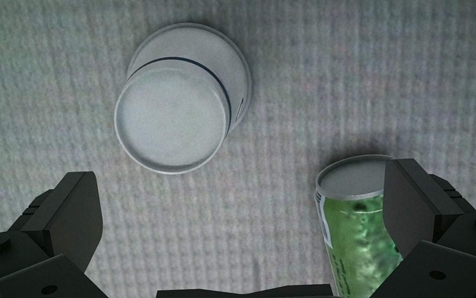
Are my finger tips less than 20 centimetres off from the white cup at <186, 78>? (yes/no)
yes

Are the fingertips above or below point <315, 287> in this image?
above

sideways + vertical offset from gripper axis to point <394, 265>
right 8.7 centimetres and down 9.2 centimetres

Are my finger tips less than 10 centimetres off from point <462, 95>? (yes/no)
no

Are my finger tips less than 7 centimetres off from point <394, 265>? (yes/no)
no

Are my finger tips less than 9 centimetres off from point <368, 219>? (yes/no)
no

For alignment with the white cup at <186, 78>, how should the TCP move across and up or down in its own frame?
left 2.3 centimetres and up 1.8 centimetres

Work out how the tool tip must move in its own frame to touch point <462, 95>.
right 13.7 centimetres, down 1.0 centimetres and forward 15.3 centimetres

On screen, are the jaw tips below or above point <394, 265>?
above

